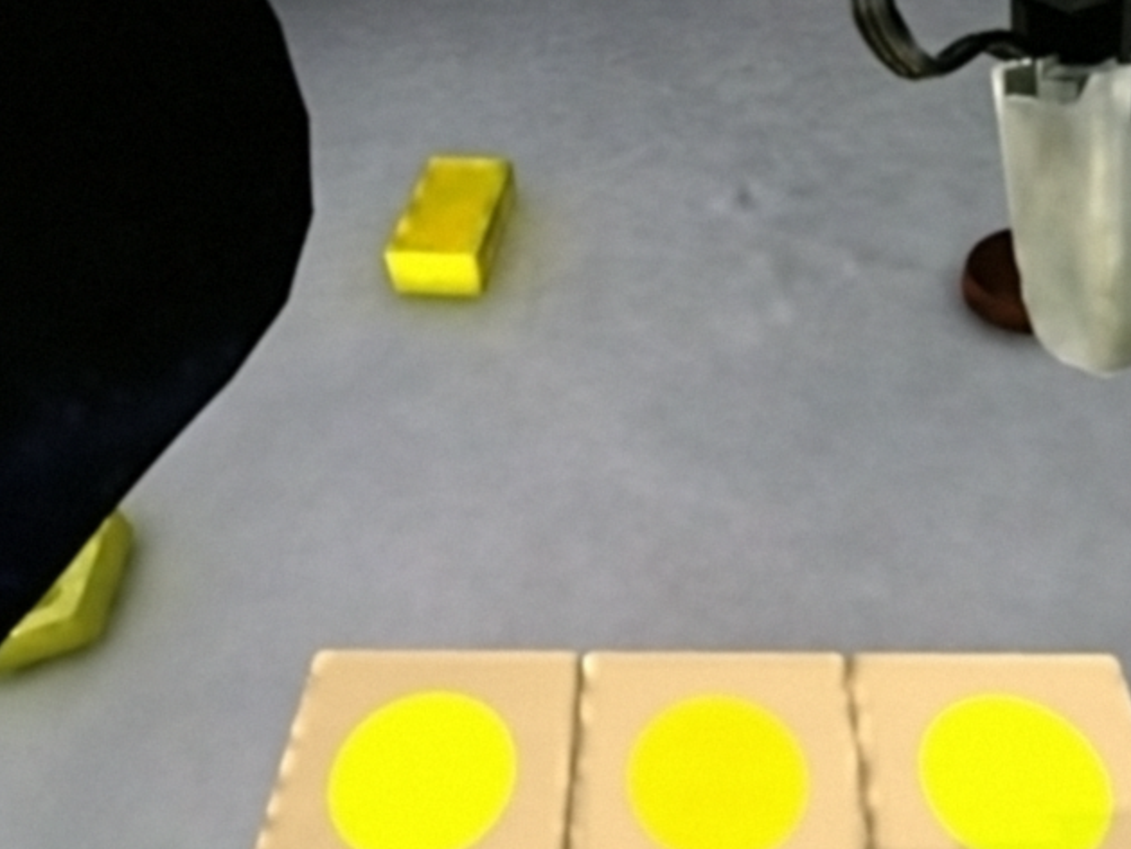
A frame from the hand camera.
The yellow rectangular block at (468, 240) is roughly 3.2 centimeters across.
